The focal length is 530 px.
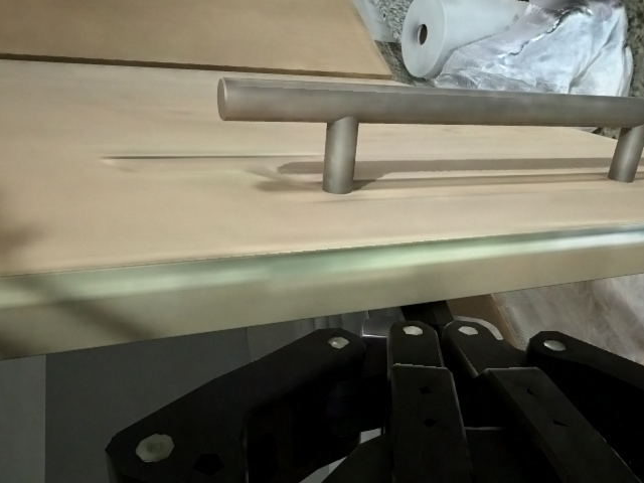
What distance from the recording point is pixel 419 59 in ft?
3.463

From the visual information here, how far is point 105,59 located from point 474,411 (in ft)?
1.480

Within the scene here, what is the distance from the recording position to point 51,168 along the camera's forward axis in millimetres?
166

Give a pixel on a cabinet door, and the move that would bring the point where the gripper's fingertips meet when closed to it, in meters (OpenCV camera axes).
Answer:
(85, 233), offset (-0.082, -0.021, -0.049)

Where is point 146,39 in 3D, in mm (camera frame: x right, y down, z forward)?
(-159, -183, 484)

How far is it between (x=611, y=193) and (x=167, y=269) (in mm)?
163

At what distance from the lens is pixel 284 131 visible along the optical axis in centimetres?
25.2

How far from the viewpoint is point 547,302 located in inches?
30.00

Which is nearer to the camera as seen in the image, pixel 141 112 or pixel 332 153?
pixel 332 153

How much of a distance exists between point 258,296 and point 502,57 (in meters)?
0.897

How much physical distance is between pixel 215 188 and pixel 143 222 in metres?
0.034

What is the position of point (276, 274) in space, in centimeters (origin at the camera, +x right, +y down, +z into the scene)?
(-1.1, 0.8, 12.2)

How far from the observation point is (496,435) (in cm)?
9.5

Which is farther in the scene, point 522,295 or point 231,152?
point 522,295

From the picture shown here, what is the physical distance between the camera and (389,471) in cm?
8.5

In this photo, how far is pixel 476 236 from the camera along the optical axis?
14.0cm

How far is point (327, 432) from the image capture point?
119mm

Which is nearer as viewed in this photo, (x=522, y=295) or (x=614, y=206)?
(x=614, y=206)
